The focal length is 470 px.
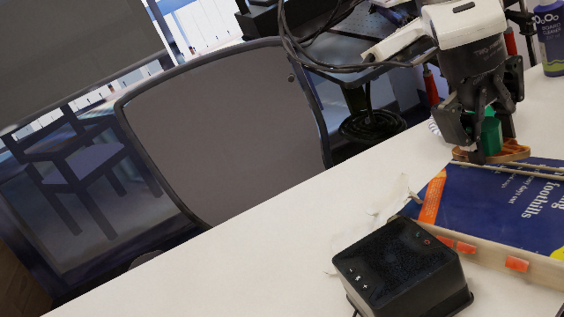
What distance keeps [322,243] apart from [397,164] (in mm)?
225

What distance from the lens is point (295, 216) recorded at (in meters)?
0.861

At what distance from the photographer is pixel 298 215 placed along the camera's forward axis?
0.860m

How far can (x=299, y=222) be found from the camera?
0.839 metres

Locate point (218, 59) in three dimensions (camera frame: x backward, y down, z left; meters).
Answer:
(-1.086, -0.229, 0.148)

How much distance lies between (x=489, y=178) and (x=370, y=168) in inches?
10.48

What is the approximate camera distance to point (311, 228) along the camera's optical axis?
0.808 metres

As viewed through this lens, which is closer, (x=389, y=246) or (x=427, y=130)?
(x=389, y=246)

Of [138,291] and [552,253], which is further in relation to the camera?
[138,291]

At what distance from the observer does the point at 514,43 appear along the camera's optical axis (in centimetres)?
104.9

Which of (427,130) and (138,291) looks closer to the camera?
(138,291)

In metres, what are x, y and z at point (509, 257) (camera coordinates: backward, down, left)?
(-0.542, 0.114, -0.262)

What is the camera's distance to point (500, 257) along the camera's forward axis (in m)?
0.558

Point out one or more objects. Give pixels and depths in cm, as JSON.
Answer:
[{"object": "coiled cord", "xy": [373, 123], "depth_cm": 124.9}, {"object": "wooden skewer", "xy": [554, 178], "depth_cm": 60.2}, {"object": "black box", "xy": [418, 287], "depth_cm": 51.6}]

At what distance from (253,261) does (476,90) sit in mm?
447

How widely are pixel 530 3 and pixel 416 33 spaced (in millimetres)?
1887

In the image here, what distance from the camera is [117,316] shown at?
816mm

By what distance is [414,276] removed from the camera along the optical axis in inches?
20.68
